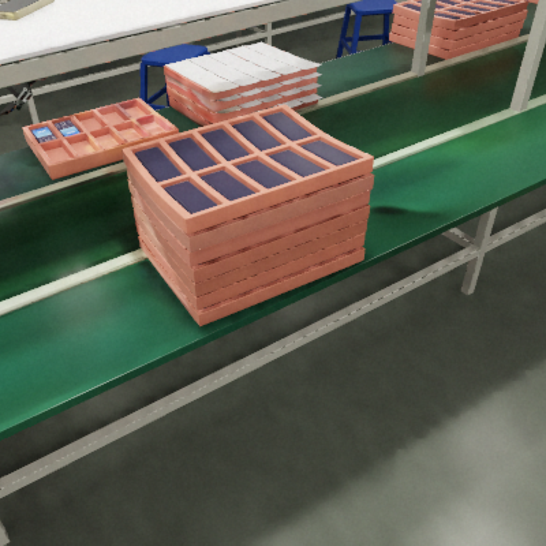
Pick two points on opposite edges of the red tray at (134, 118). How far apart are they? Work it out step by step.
True span ≈ 40.4 cm
Edges: (35, 154), (166, 120)
Span in the image = sqrt((166 - 35)^2 + (154 - 120)^2) = 135 px
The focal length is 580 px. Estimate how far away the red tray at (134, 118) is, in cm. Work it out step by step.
Depth = focal length * true span / span in the image = 580 * 40.4 / 135 = 173.6 cm
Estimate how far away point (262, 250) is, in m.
1.079
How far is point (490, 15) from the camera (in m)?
2.144
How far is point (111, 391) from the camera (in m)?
1.967
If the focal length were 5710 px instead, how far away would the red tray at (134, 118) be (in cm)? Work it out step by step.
Depth = focal length * true span / span in the image = 5710 * 40.4 / 135 = 1708.8 cm
